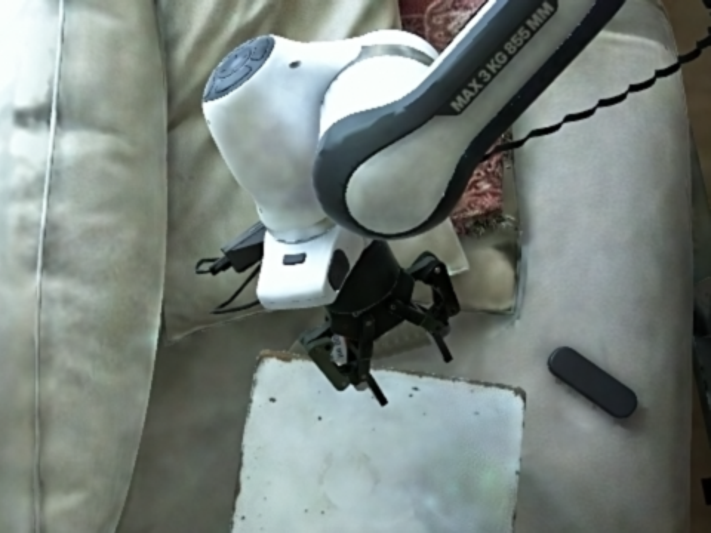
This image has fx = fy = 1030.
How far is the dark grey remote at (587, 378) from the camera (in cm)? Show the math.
Actual size: about 11.4 cm
Edge pixels: (551, 353), (633, 411)
Size in the image = sqrt((633 - 551)^2 + (411 - 353)^2) = 100 px
Distance = focal length * actual size / size in the image = 1030 * 11.4 / 100 = 117.4 cm
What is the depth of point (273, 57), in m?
0.73
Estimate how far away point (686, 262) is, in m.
1.28
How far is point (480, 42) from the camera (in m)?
0.62
